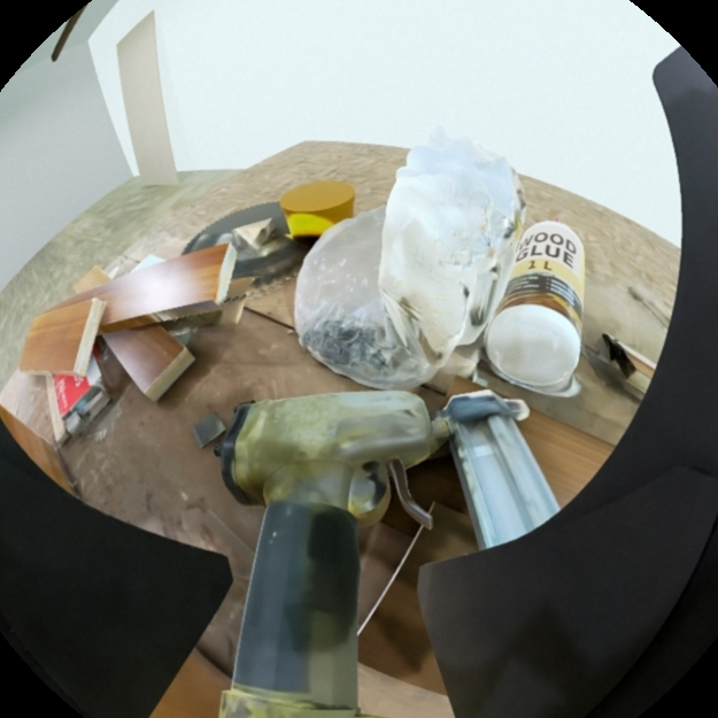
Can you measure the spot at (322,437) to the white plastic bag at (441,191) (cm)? approx 14.3 centimeters
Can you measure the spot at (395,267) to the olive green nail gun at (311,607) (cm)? approx 15.8 centimeters
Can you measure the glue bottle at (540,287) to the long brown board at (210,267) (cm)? approx 27.7 centimeters
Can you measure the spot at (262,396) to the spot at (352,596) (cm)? approx 18.0 centimeters
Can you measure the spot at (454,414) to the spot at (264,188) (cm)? approx 54.3 centimeters
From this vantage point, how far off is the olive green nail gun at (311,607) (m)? Maybe 0.085 meters.
